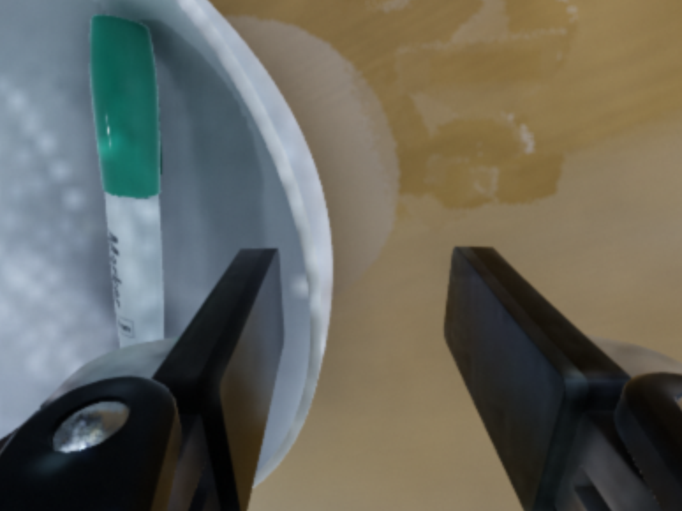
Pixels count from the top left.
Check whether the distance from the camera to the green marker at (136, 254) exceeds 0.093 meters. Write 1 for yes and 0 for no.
1
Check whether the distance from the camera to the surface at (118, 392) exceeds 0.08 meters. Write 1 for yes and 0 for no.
0
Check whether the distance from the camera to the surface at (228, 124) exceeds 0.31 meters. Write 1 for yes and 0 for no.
0
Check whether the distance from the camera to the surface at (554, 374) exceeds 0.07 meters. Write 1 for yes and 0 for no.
0
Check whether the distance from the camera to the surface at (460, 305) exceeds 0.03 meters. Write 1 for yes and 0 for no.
1
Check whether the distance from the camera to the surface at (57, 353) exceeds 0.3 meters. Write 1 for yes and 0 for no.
0
